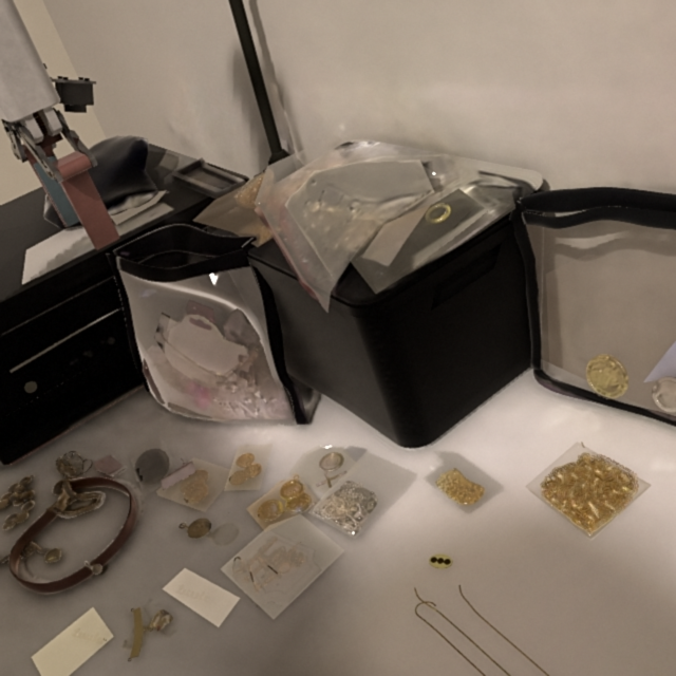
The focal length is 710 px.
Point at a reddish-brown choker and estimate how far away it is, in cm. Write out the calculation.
Pixel: (43, 521)
Edge pixels: (36, 592), (113, 479)
Size in the image = sqrt((113 - 36)^2 + (592 - 479)^2) = 137 px
True size: about 11.7 cm
Distance = focal length * true size / size in the image = 710 * 11.7 / 137 = 60.6 cm
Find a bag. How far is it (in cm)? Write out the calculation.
Pixel: (446, 208)
Edge pixels: (357, 269), (499, 188)
Size in the image = sqrt((499 - 357)^2 + (269 - 188)^2) = 163 px
True size: about 12.3 cm
Distance = focal length * true size / size in the image = 710 * 12.3 / 163 = 53.6 cm
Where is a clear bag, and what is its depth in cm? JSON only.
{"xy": [336, 199], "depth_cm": 55.5}
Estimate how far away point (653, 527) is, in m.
0.47
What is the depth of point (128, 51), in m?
1.20
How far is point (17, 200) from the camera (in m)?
0.97
